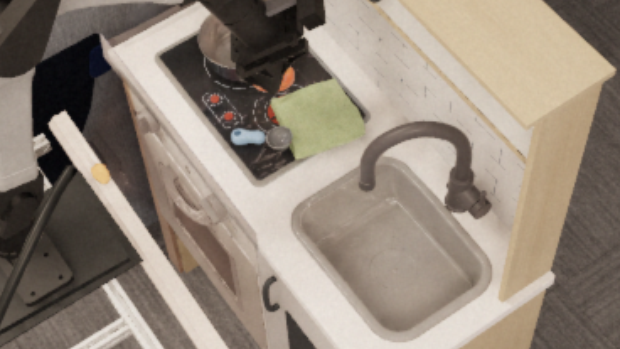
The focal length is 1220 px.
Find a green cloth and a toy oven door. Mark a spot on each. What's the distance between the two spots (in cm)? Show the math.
Green cloth: pixel (337, 117), depth ≈ 168.6 cm
Toy oven door: pixel (181, 204), depth ≈ 180.5 cm
Gap across the image ≈ 26.0 cm
Depth gap = 180.5 − 168.6 = 11.9 cm
Straight-line distance = √(gap across the image² + depth gap²) = √(26.0² + 11.9²) = 28.6 cm
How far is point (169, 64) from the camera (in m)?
1.756
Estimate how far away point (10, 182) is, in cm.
144.9
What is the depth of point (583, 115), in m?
1.252
